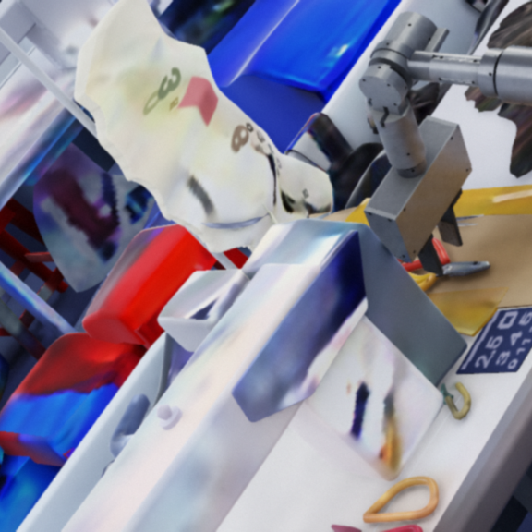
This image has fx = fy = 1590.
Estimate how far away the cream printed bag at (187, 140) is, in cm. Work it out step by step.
Real size ≈ 15.8 cm
Endpoints: (143, 185), (229, 100)
Apparent size = √((229 - 143)² + (185 - 100)²) = 121 px
Distance from the camera = focal length × real size / apparent size = 1590 × 15.8 / 121 = 207.6 cm
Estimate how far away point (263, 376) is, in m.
1.643
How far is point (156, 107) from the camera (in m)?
1.960
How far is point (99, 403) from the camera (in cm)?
340.6
